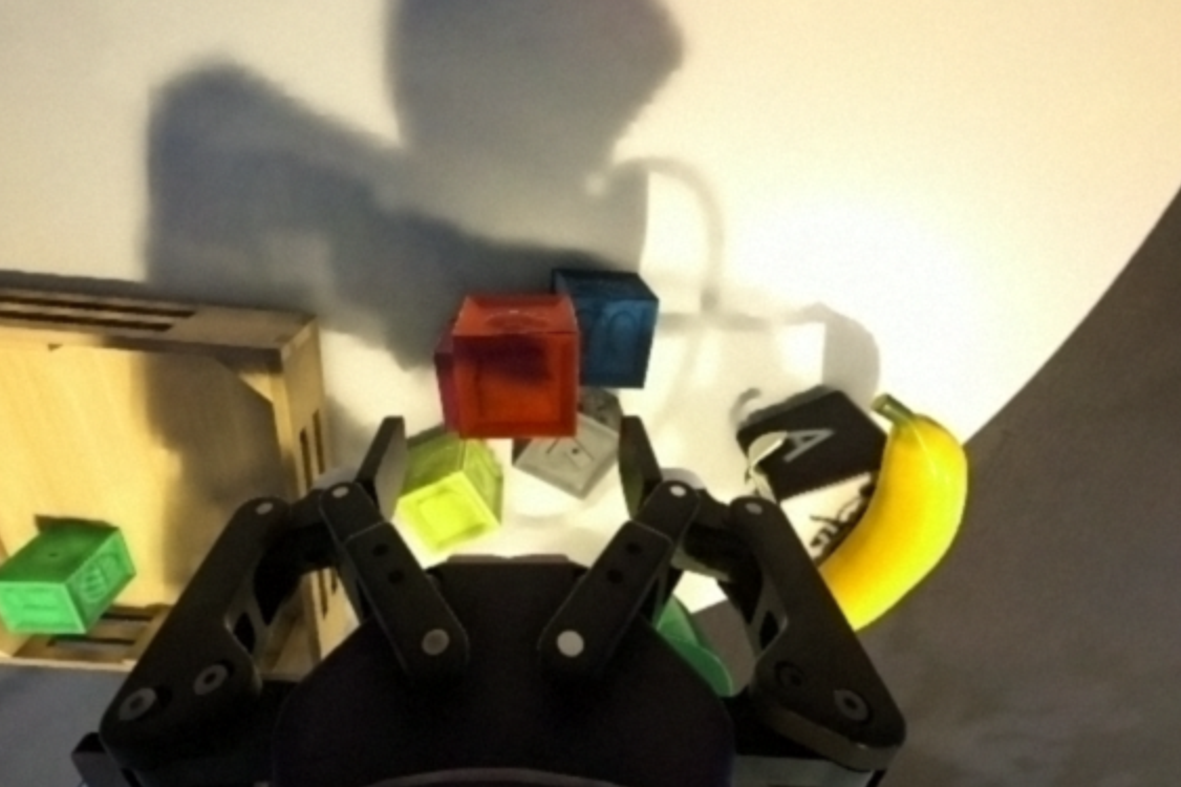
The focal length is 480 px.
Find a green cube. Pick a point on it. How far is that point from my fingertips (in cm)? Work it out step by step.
Where the fingertips would meet: pixel (513, 423), depth ~ 18.9 cm
Green cube: pixel (57, 559), depth ~ 35.3 cm
Forward = object depth - fingertip depth = 35.3 - 18.9 = 16.4 cm
Right of the fingertips ~ -33.9 cm
Down from the fingertips ~ 12.7 cm
Straight-line distance = sqrt(forward**2 + right**2 + down**2) = sqrt(16.4**2 + (-33.9)**2 + 12.7**2) = 39.7 cm
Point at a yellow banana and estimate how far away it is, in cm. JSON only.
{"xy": [921, 506], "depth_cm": 24.4}
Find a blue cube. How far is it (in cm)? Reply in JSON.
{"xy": [630, 322], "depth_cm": 25.7}
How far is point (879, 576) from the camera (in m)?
0.264
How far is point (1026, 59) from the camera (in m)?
0.250
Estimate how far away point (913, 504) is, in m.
0.246
